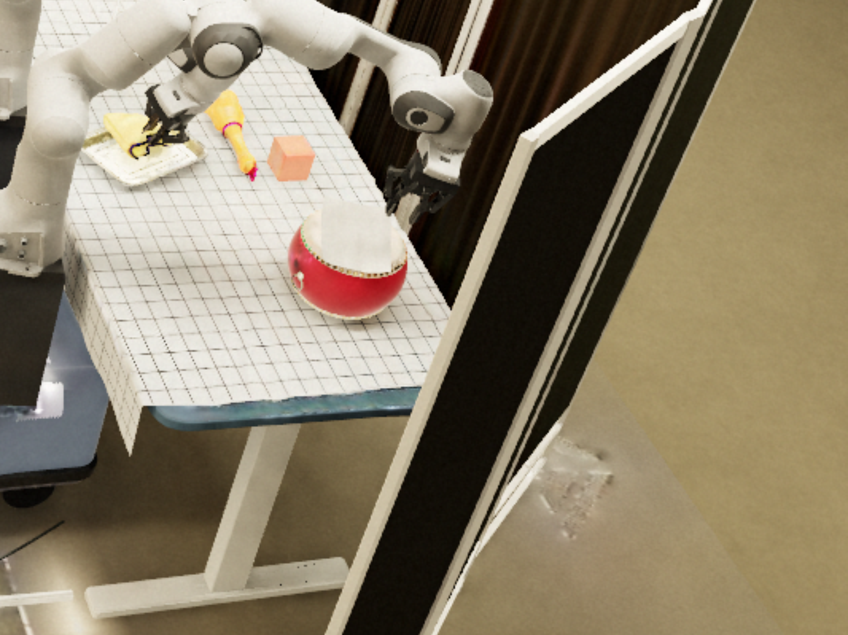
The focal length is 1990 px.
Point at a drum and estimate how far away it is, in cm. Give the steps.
Location: (373, 295)
Endpoints: (288, 255), (405, 281)
Size in pixels = √((405 - 288)² + (281 - 255)²) = 120 px
Real size ≈ 23.2 cm
Depth = focal length × real size / size in pixels = 1990 × 23.2 / 120 = 384.7 cm
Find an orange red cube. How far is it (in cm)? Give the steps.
Location: (285, 167)
Endpoints: (267, 158), (315, 158)
Size in pixels = 315 - 267 = 48 px
Real size ≈ 10.5 cm
Depth = focal length × real size / size in pixels = 1990 × 10.5 / 48 = 435.3 cm
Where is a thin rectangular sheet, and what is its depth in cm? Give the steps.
Location: (349, 244)
Endpoints: (321, 233), (391, 233)
Size in pixels = 391 - 321 = 70 px
Real size ≈ 14.2 cm
Depth = focal length × real size / size in pixels = 1990 × 14.2 / 70 = 403.7 cm
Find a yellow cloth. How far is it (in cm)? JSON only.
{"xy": [134, 142], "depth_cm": 406.3}
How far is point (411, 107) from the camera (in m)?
3.566
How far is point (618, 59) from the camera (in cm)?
421.7
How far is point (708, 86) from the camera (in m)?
4.034
